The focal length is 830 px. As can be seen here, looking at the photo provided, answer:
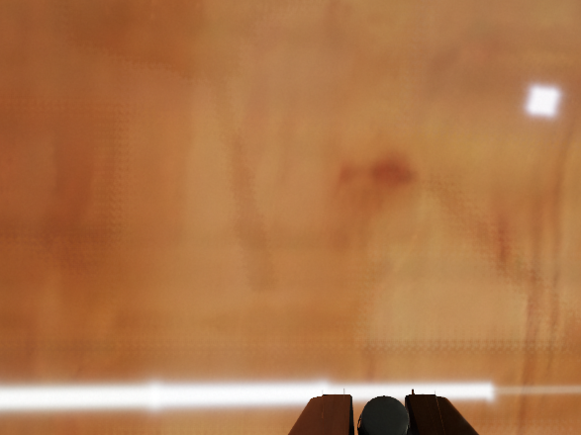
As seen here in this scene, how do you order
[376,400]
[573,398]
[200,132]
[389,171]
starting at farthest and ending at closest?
[573,398] → [389,171] → [200,132] → [376,400]

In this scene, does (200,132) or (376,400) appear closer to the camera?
(376,400)

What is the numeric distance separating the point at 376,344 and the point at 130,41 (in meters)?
0.17

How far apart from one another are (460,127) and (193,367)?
14.8 cm

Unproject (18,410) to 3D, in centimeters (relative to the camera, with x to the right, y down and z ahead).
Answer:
(-11.0, 7.8, 34.4)

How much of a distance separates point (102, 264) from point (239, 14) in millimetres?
109

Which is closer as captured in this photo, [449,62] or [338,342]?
[449,62]

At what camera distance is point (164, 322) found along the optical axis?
0.34m

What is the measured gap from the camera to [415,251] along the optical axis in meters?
0.35

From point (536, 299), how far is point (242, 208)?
0.14 metres

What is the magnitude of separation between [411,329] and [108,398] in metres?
0.13

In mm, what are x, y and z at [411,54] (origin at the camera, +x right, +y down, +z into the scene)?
(45, -61, 311)

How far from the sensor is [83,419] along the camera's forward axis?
1.156 ft

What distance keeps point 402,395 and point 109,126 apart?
18.2 cm

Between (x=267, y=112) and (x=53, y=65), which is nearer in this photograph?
(x=53, y=65)

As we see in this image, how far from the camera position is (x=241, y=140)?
1.026 ft

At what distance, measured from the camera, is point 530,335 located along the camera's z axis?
0.38 m

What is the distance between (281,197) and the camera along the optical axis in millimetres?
326

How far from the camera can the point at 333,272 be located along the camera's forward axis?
0.35 metres

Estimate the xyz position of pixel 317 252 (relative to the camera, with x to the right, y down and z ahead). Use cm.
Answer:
(1.1, 1.4, 34.0)

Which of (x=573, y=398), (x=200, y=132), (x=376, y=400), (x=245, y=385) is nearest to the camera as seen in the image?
(x=376, y=400)

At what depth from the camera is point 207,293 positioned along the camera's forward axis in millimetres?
338

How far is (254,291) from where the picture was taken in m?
0.34
